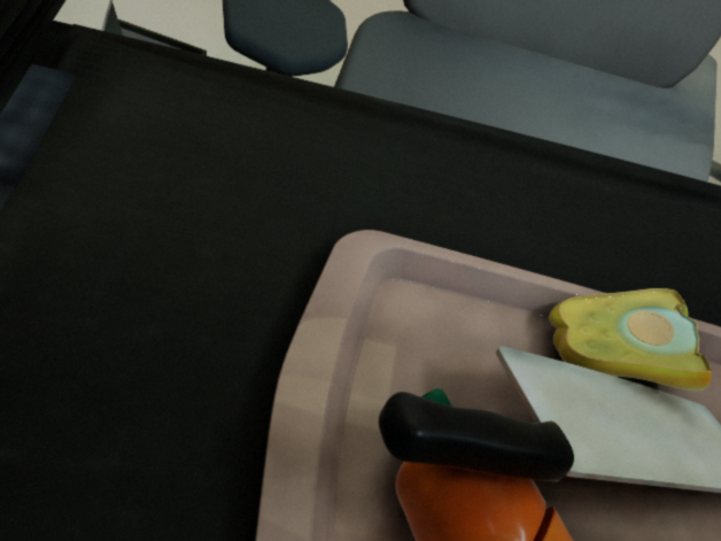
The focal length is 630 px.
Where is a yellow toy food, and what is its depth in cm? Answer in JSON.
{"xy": [606, 342], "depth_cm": 23.8}
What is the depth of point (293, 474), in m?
0.176
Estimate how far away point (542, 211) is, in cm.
30.8
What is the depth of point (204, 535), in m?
0.171
